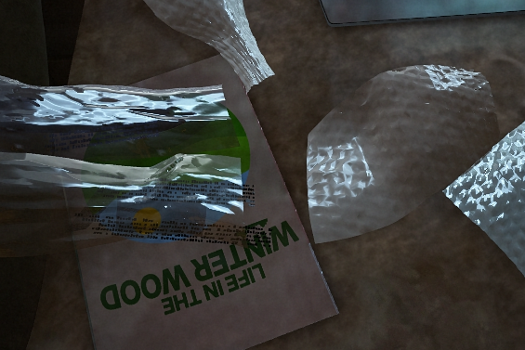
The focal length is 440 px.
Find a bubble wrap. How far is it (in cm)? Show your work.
Location: (426, 108)
Opposite edges: (308, 202), (485, 78)
Size in the image = sqrt((485 - 308)^2 + (202 - 78)^2) = 216 px
Actual size: about 13.4 cm
Depth = focal length * actual size / size in the image = 440 * 13.4 / 216 = 27.3 cm
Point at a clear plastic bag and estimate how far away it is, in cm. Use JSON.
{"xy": [160, 119], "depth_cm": 27.7}
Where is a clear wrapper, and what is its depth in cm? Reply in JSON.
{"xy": [23, 221], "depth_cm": 24.2}
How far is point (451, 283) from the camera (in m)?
0.282
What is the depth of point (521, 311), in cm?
27.2
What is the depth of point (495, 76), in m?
0.336
